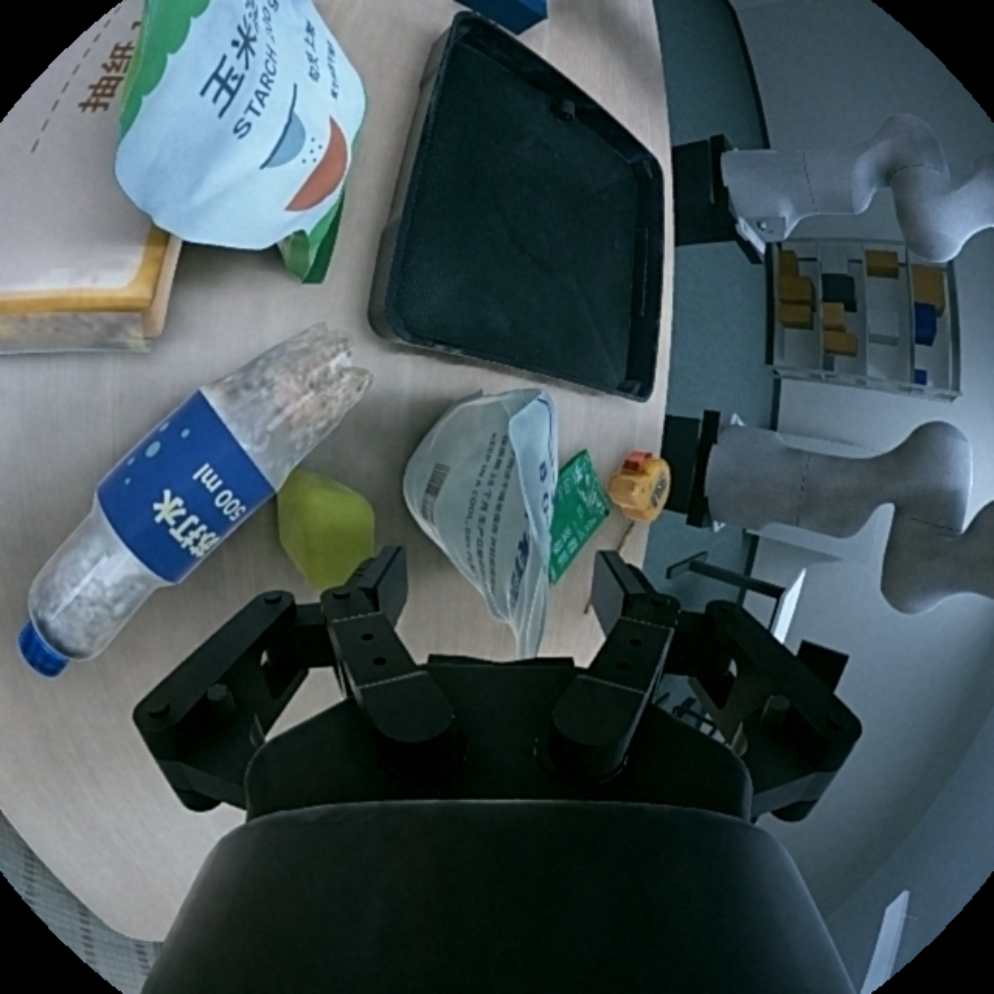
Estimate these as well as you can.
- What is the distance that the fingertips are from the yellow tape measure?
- Around 28.0cm.
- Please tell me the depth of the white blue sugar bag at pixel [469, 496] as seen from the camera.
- Around 20.9cm.
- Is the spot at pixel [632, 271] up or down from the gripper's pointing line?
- Up.
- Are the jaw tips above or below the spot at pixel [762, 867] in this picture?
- Above.
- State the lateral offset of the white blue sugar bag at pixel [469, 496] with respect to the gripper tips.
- Left: 1.5cm.
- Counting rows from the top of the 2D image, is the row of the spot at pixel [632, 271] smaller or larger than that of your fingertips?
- Smaller.
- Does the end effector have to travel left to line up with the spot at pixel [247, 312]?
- Yes.
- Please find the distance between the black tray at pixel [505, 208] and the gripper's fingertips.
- Around 27.0cm.
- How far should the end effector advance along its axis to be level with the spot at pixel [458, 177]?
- Around 14.5cm.
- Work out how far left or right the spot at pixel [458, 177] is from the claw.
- Left: 2.8cm.
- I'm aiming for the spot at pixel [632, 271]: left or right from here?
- Right.
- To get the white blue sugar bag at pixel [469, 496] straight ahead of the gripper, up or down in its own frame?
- Up.
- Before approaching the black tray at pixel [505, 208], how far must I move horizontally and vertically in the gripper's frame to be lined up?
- Right: 0.4cm, then up: 20.6cm.
